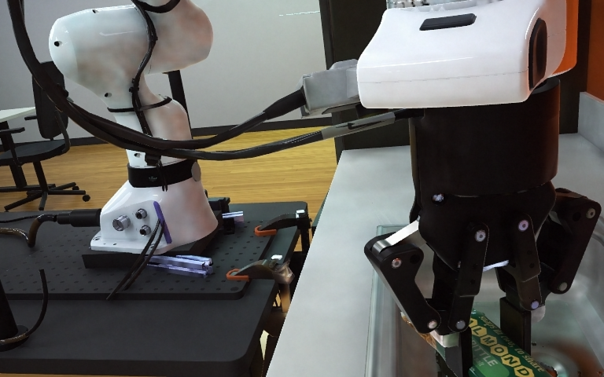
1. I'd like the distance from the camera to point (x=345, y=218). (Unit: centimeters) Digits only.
97.4
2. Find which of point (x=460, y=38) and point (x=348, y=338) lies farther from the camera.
point (x=348, y=338)
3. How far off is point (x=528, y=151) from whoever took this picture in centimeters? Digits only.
23.9
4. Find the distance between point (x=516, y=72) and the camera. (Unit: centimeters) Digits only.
17.6
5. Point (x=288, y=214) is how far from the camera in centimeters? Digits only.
97.5
